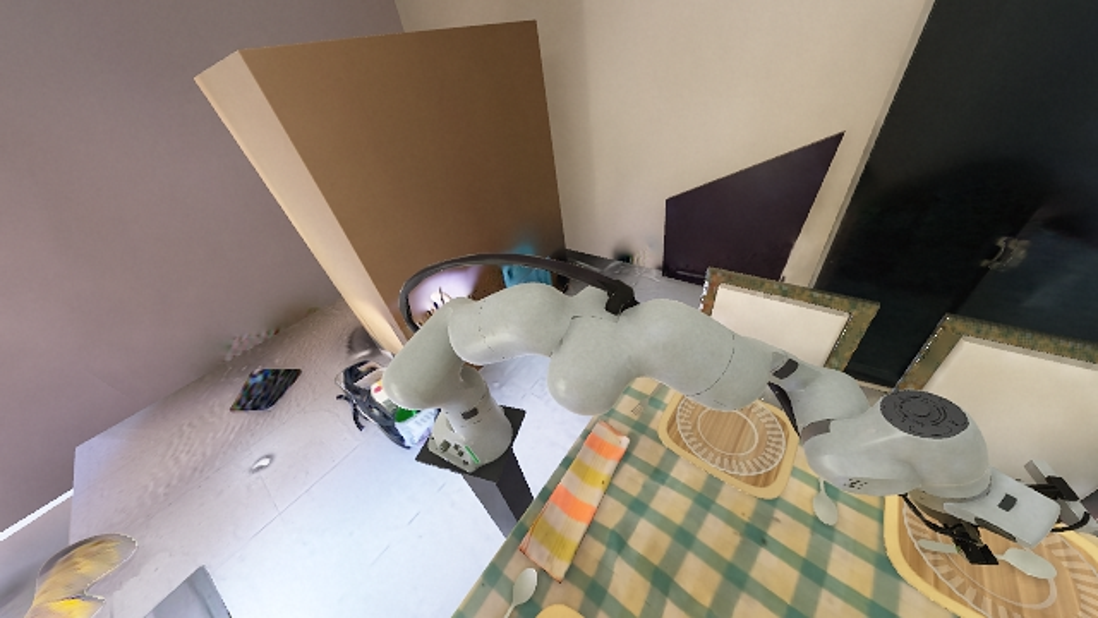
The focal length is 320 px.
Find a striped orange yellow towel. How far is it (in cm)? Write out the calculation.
Position in the image: (572, 517)
Endpoints: (538, 566), (621, 434)
Apparent size = √((621 − 538)² + (566 − 434)²) = 156 px
Physical size ≈ 32.5 cm
Depth = focal length × physical size ÷ apparent size = 320 × 32.5 ÷ 156 = 66.7 cm
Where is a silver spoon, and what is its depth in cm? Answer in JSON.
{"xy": [525, 582], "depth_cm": 61.8}
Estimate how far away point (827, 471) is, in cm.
44.9
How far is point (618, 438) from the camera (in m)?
0.802
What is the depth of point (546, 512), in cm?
69.8
